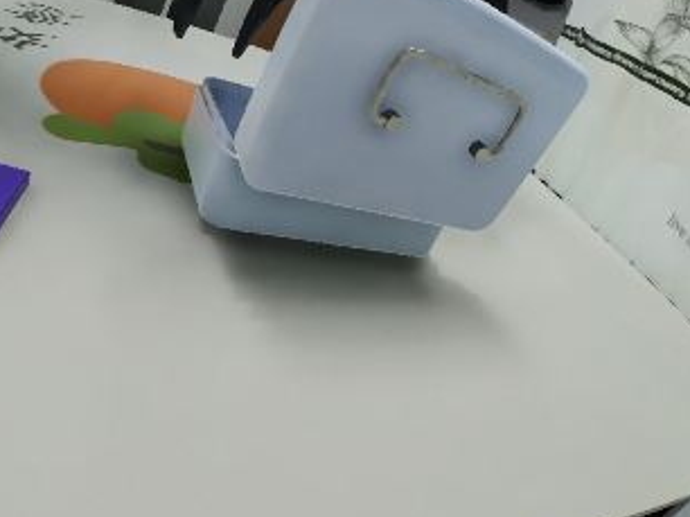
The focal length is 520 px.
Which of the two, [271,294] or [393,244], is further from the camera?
[393,244]

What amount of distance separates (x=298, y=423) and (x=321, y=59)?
0.109 metres

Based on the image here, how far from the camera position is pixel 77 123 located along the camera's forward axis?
0.243m

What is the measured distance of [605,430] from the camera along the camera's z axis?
0.672 feet

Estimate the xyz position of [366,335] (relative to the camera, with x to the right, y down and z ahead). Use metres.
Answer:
(0.008, 0.029, 0.198)

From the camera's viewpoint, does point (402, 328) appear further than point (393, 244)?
No

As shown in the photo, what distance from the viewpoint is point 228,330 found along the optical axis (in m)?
0.168

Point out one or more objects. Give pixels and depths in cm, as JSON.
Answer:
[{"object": "box", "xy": [348, 120], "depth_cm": 17.0}]

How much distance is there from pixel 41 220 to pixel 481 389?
181mm

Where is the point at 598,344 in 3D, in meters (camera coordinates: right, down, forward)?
(0.151, 0.052, 0.281)

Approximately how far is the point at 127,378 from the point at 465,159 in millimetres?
146

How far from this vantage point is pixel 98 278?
0.160 m

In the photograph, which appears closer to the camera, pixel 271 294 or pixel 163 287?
pixel 163 287

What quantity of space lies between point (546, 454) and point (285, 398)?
4.00 inches

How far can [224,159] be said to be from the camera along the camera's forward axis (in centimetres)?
19.6

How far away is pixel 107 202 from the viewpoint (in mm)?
198

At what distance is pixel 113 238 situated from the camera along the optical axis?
181 mm

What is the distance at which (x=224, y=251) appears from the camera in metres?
0.206
